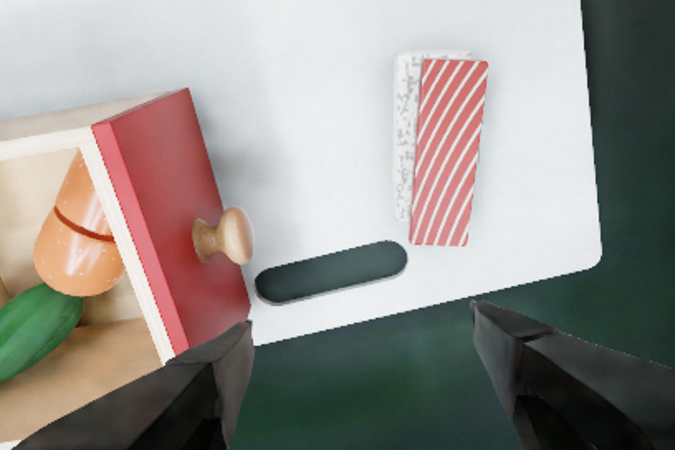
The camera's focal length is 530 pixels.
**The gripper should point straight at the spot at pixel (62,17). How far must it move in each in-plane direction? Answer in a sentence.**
Adjust 0.121 m left and 0.065 m up.

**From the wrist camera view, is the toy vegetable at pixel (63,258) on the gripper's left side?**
Yes.

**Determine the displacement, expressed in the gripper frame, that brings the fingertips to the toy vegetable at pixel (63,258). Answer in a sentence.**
The gripper should go 0.122 m left, 0.022 m down and 0.075 m forward.

